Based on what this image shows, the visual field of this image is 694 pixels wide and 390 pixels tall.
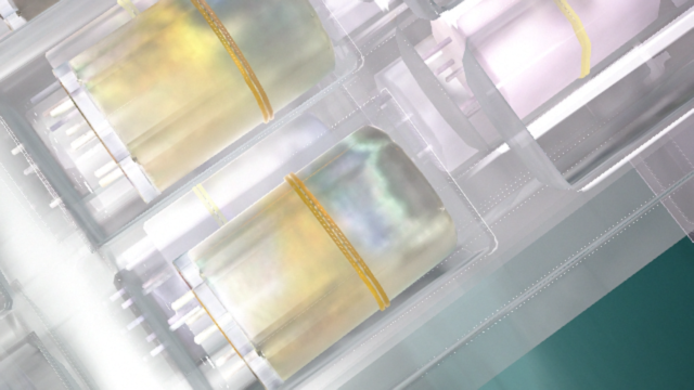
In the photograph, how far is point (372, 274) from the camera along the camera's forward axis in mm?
284

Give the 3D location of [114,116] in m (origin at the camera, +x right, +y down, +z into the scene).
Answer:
(-0.054, -0.018, 0.283)

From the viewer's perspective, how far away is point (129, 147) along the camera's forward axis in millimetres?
284

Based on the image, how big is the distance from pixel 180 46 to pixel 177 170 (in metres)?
0.031

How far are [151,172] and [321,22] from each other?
0.054 meters

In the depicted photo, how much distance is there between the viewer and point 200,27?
28.7 cm

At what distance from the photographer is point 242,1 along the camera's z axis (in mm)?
288

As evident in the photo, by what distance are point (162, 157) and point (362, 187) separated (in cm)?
4.8

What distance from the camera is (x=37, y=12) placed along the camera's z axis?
30.2 centimetres

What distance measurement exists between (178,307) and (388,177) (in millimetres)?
59

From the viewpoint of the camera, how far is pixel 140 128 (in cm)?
28.4

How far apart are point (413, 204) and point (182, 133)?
57 mm

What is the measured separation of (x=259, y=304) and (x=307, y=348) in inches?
0.69

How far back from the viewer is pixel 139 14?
0.298 m

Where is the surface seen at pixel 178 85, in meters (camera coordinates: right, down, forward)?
(-0.039, -0.026, 0.285)

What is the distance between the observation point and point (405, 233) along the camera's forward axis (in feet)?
0.933

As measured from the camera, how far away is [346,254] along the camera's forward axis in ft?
0.921

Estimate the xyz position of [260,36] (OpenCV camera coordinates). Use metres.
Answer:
(-0.020, -0.037, 0.288)
